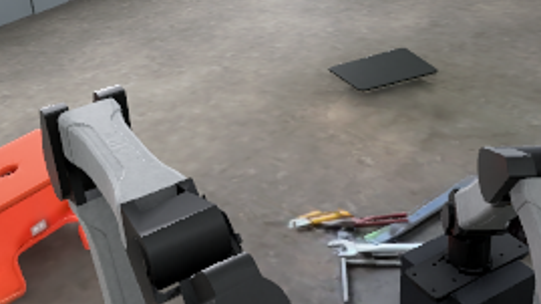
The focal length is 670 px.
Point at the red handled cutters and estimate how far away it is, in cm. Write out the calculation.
Location: (346, 224)
Edge pixels: (296, 221), (390, 223)
Apparent size = sqrt((390 - 296)^2 + (223 - 221)^2) = 94 px
Physical size ≈ 18.5 cm
Distance from the camera = focal length * physical size / apparent size = 670 * 18.5 / 94 = 131.9 cm
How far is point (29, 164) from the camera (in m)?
1.36
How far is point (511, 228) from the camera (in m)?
1.28
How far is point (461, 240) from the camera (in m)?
1.01
